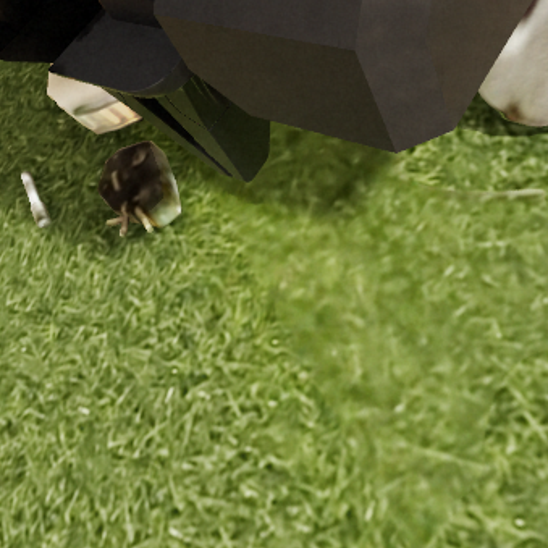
From the camera, how far is point [463, 39] in cm?
9.2
What depth does the camera see point [304, 34] at in cm?
8.9
If I'm looking through this camera, how far away is point [118, 59] in cm?
14.2
What's the 3D distance point [434, 75] to point [463, 39] in cm?
0.7
How far into the scene is point [151, 73], counting from the camera in cm?
13.6
Distance from camera to point [511, 99] minus distance to point [181, 39]: what is it in cm?
10.9
At what distance from the camera does point [434, 75] appear in cm?
9.0
Tell me the distance between point [511, 99] and point [151, 73]. Give it in cm.
12.0
